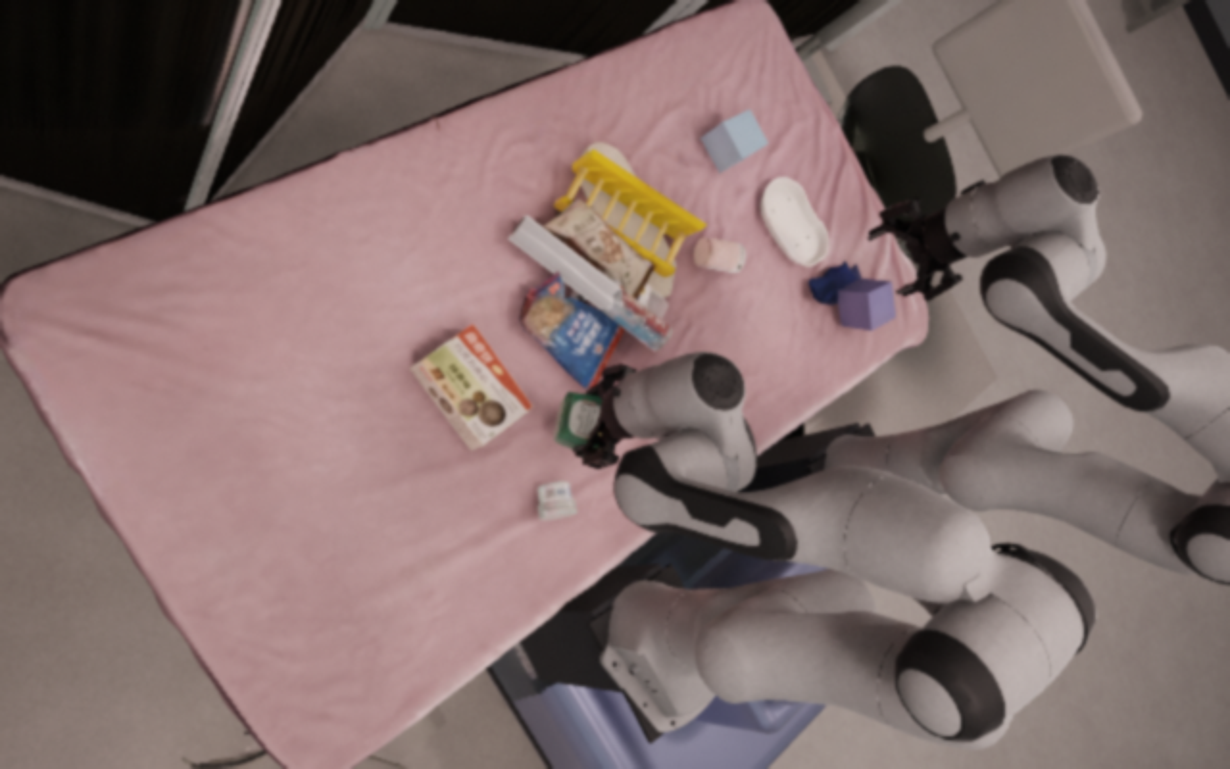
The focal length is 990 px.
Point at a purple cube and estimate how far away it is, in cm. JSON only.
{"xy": [865, 302], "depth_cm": 174.9}
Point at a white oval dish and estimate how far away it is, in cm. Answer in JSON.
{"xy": [810, 243], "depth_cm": 181.3}
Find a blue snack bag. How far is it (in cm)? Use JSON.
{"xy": [562, 333], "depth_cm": 149.1}
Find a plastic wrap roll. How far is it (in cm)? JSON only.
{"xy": [581, 270], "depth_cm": 150.2}
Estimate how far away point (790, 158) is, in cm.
183.7
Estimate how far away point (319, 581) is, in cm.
128.0
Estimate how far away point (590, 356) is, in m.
1.52
